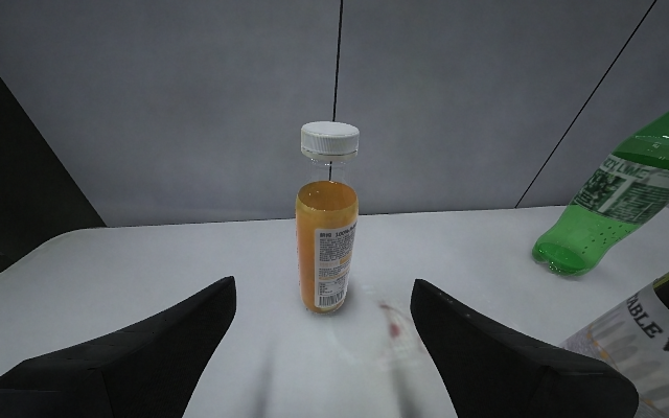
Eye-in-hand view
(1) the orange juice bottle @ (339,209) further from lens than the green soda bottle @ (593,219)
Solution: No
(2) the surface at (329,333) further from lens than the surface at (141,284)
Solution: No
(3) the surface at (454,270) further from lens than the surface at (286,370)
Solution: Yes
(4) the surface at (548,323) further from lens than the surface at (344,346)
Solution: Yes
(5) I need to know: is the surface at (29,325) over 0.1 m from the camera?
Solution: Yes
